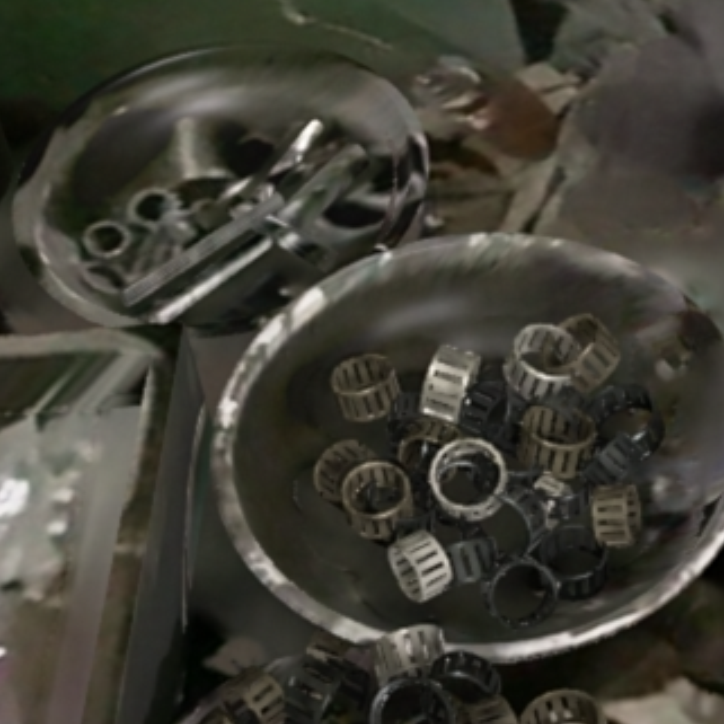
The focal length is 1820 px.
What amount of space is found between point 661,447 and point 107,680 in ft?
0.929

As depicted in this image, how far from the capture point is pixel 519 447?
822 mm

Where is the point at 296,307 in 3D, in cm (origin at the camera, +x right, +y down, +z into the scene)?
(-3.1, -2.5, 85.8)

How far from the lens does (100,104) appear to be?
100.0cm

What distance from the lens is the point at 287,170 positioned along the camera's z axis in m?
0.977

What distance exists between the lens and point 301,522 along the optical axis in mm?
826

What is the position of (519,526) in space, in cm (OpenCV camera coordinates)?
(7.1, 7.4, 82.0)

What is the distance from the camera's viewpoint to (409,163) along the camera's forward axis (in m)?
0.944

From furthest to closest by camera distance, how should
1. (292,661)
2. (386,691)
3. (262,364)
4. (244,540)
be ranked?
(262,364)
(244,540)
(292,661)
(386,691)

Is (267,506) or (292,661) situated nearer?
(292,661)

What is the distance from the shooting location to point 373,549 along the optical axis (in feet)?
2.693

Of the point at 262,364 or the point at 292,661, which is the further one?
the point at 262,364

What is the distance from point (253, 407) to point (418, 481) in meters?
0.085

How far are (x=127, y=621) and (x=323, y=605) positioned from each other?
0.279 ft

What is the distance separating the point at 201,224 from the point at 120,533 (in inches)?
10.52

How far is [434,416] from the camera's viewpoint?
2.771 feet

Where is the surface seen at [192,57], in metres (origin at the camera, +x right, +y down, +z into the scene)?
(-0.094, -0.168, 1.011)

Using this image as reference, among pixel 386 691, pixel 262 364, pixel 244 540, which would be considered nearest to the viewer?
pixel 386 691

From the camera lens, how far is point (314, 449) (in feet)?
2.804

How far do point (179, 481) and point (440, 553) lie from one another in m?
0.120

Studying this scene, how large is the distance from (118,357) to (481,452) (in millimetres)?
167

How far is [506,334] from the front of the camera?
2.901 ft
